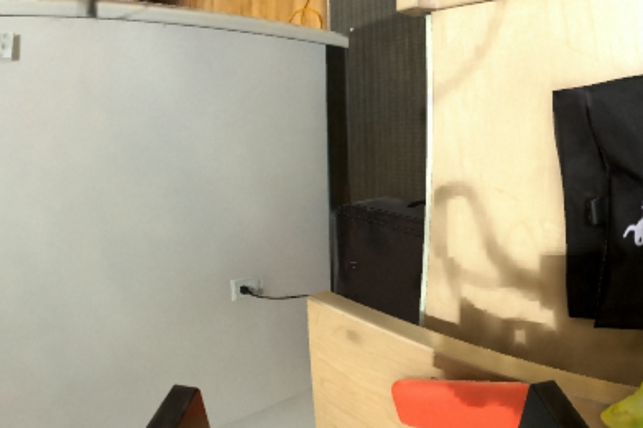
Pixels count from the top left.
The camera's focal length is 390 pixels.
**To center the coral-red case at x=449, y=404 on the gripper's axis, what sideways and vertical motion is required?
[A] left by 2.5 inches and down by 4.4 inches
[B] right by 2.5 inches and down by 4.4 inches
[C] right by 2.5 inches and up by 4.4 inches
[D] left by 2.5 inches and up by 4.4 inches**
B

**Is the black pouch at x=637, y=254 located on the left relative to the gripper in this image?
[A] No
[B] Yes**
A

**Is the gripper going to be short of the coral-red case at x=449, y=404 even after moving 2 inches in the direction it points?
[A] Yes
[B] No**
A

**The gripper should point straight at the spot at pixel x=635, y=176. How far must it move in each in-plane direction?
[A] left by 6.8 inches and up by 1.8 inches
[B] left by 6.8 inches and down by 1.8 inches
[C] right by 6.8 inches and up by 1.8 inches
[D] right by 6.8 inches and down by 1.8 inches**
C

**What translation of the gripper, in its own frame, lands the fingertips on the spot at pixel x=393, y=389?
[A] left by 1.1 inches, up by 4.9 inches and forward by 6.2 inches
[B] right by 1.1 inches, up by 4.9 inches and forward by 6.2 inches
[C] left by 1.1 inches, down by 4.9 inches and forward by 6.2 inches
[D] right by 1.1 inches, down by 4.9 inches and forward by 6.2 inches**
D

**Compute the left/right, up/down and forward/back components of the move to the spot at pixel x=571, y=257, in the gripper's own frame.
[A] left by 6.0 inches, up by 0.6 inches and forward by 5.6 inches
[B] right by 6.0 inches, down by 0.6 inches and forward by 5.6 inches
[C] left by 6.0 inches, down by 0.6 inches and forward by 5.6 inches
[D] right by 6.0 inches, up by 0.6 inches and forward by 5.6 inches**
B

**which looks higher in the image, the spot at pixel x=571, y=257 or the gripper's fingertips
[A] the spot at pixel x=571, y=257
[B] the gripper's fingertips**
A

